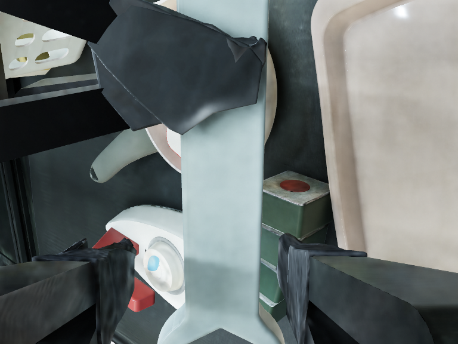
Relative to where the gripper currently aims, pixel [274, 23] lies three centimetres to the right and six centimetres up.
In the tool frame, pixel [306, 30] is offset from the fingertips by five centimetres to the right, five centimetres up and sixteen centimetres forward.
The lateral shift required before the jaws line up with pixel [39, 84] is five centimetres to the left.
